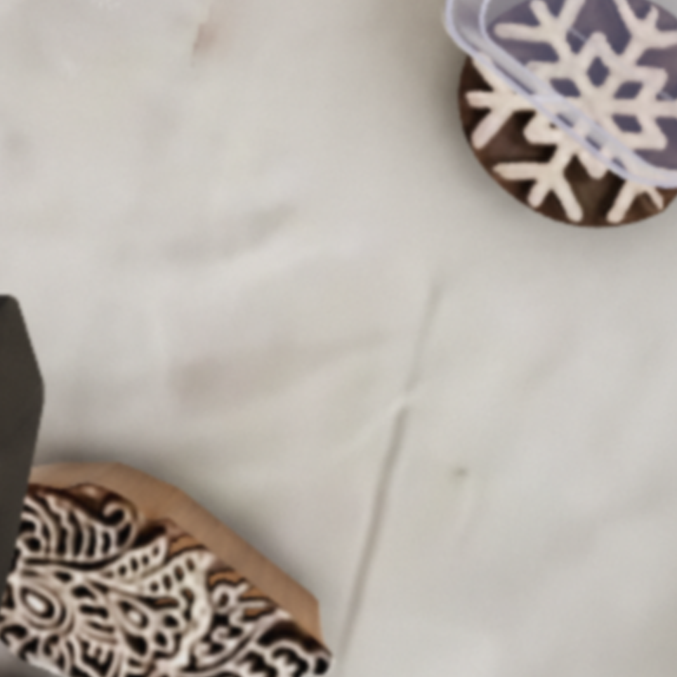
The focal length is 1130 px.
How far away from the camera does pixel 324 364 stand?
0.29 meters

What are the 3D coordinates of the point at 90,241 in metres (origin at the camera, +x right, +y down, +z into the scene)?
(-0.062, -0.025, 0.291)

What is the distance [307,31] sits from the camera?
0.925 feet

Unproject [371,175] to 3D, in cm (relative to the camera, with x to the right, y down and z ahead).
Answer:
(0.9, -4.1, 28.5)

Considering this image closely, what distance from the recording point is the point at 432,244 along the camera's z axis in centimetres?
28.5

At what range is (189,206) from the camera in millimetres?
288

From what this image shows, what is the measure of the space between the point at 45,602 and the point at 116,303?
7.3 centimetres

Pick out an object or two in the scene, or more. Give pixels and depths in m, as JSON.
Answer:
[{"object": "carved wooden printing block", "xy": [107, 597], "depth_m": 0.269}]

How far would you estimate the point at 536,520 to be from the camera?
29.1cm

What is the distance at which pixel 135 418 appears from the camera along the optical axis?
0.29 metres

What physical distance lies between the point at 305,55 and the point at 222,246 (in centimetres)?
5.2

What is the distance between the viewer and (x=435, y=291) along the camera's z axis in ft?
0.94

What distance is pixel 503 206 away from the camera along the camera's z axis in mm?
283
